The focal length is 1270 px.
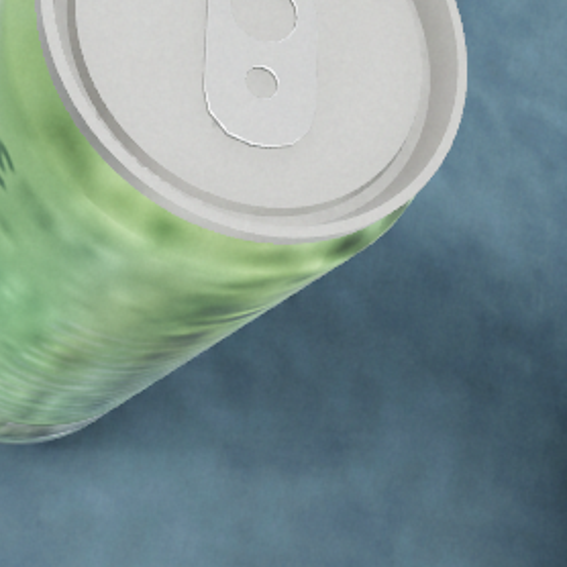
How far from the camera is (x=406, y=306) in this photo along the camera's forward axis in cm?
31.6

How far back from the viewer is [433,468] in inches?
12.09

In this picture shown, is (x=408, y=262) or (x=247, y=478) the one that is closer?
(x=247, y=478)

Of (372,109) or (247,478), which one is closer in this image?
(372,109)

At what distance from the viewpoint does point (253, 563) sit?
0.284m

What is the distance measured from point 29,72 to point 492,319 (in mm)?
202

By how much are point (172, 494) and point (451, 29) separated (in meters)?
0.152

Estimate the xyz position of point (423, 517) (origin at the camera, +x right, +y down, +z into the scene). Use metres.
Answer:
(0.033, 0.055, 0.303)

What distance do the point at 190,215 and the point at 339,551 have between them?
0.170 m

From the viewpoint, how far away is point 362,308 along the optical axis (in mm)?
311

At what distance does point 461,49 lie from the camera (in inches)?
6.22

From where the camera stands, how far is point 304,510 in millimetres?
292

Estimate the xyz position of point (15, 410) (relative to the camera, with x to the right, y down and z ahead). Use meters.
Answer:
(-0.047, 0.023, 0.234)

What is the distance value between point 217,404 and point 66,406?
0.220ft

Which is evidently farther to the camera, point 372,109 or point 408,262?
point 408,262

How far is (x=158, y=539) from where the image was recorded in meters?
0.278

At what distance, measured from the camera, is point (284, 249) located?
14.8 centimetres
